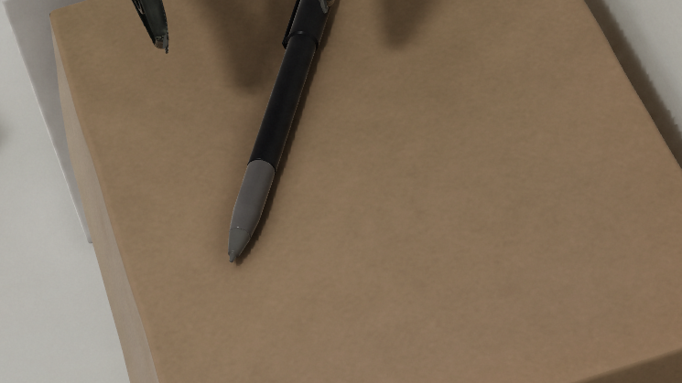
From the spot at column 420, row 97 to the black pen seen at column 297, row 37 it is 52 mm.
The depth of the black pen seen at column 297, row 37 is 798 mm.
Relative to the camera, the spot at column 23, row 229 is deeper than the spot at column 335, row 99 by 196 mm.
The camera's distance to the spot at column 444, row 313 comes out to 701 mm.
